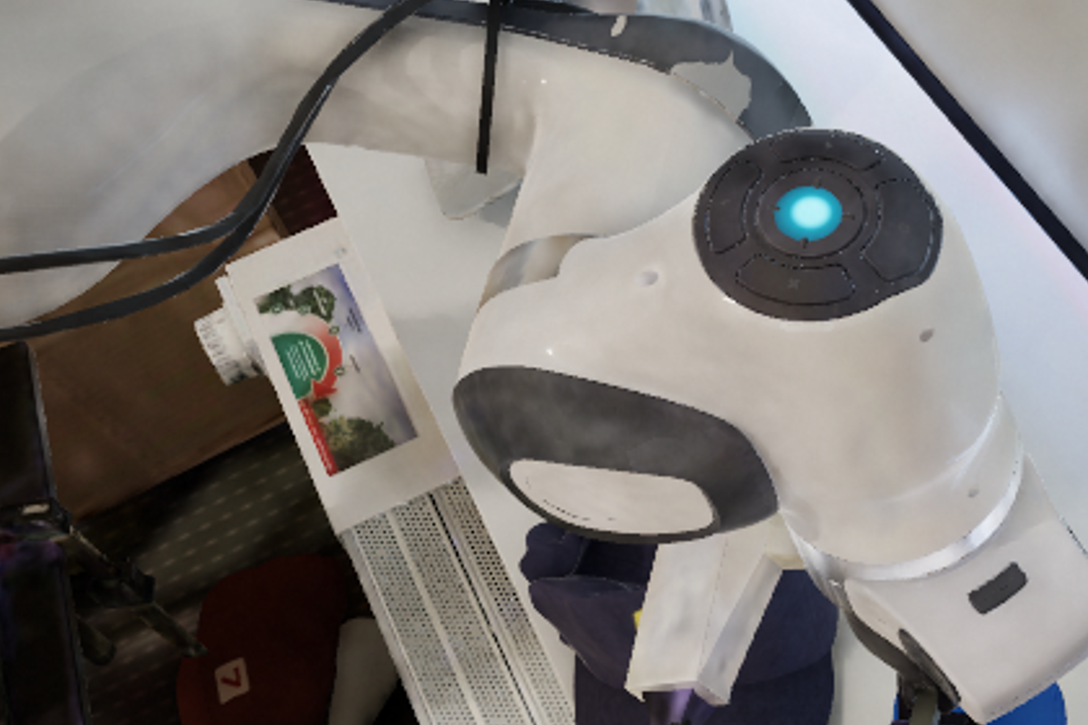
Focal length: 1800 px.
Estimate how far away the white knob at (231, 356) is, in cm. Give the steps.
Actual span ≈ 6.0 cm
Opposite edges: (208, 316), (245, 380)
Span in pixels = √((245 - 208)² + (380 - 316)²) = 74 px
Distance from the camera = focal length · actual span / span in pixels = 1800 · 6.0 / 74 = 145.9 cm
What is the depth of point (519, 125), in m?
0.628
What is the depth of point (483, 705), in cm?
129.0
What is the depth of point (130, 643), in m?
2.094
